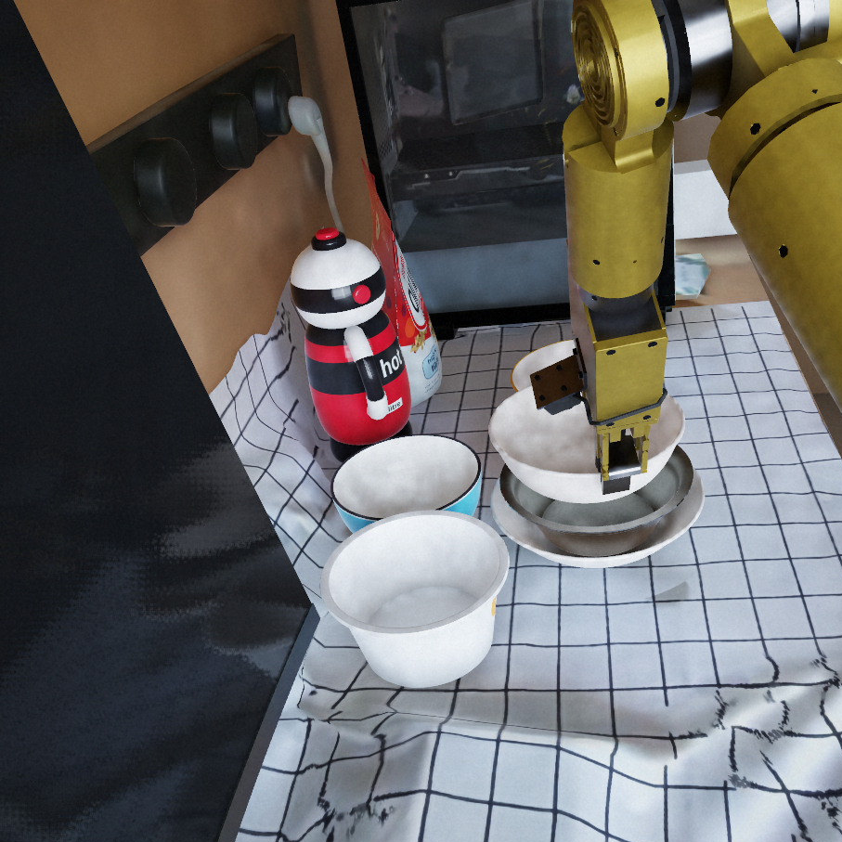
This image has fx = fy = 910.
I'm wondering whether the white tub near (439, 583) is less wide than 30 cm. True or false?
True

